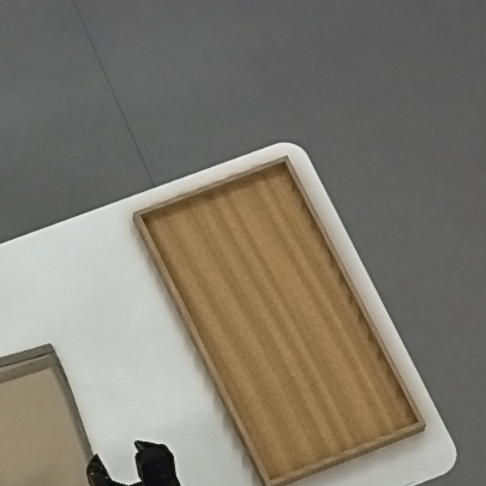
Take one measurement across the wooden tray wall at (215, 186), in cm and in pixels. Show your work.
True size ≈ 24.2 cm
Edge pixels: (140, 214), (284, 161)
Size in pixels = sqrt((284 - 140)^2 + (214 - 161)^2) = 153 px
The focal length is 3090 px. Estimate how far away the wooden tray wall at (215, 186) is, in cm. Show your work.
Distance from the camera = focal length * true size / size in pixels = 3090 * 24.2 / 153 = 488.7 cm
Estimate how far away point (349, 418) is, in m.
4.61
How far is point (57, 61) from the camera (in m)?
5.76
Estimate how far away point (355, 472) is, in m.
4.58
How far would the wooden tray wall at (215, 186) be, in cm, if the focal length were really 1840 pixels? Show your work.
Distance from the camera = focal length * true size / size in pixels = 1840 * 24.2 / 153 = 291.0 cm
